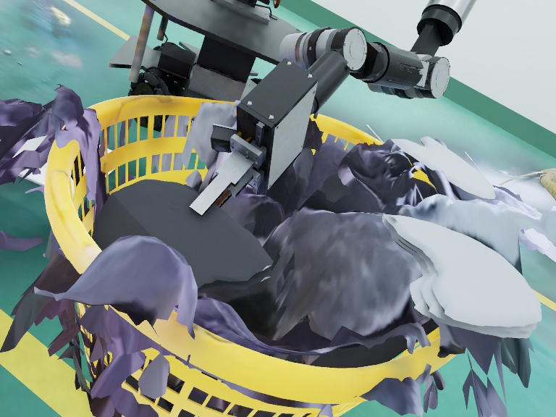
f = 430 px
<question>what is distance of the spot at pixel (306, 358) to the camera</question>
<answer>Depth: 44.4 centimeters.</answer>
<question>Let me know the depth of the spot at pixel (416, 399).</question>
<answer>That's 34.0 centimeters.</answer>
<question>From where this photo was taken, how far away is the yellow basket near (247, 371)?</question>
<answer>Maybe 29.9 centimeters.</answer>
